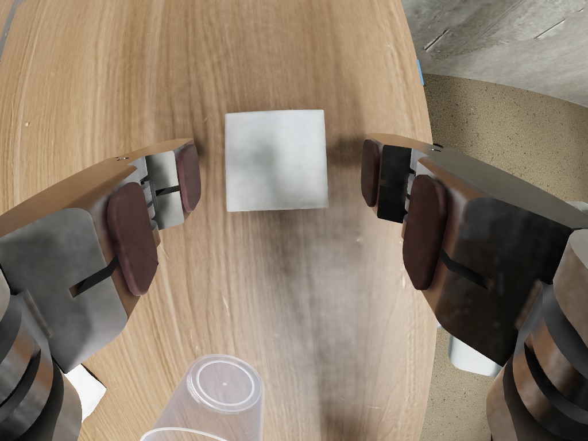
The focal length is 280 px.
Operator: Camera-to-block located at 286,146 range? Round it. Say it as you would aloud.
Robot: six inches
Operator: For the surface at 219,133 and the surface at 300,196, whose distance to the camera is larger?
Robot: the surface at 219,133
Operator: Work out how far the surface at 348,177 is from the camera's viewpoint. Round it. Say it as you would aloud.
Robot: eight inches
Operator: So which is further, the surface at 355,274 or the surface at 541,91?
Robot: the surface at 541,91
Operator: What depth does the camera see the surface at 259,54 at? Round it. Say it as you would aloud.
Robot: seven inches
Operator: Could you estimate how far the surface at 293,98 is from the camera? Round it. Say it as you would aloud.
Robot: seven inches
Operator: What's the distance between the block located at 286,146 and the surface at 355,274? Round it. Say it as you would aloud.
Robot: four inches
